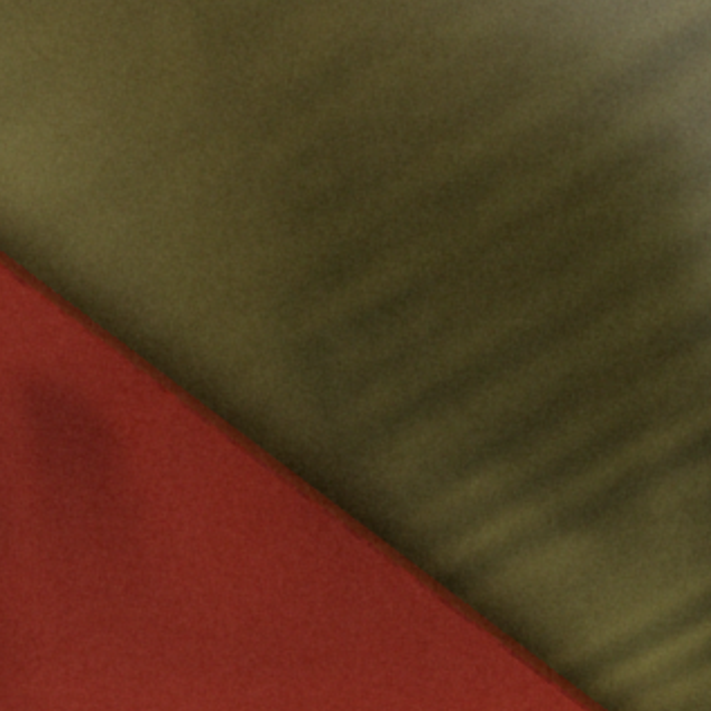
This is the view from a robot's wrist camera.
Measured in 3D, the distance from the spot at (400, 682) to the spot at (326, 606) is 0.009 meters.
The photo places the spot at (202, 700) at a depth of 0.116 meters.
The distance from the spot at (202, 700) to the spot at (28, 673) is 0.014 meters.
The spot at (28, 673) is at a depth of 0.117 meters.
Looking through the camera, the spot at (326, 606) is about 0.113 meters away.
The camera is separated from the spot at (400, 682) by 0.114 meters.
A straight line from the spot at (106, 400) to the spot at (220, 615) would be 0.019 meters long.
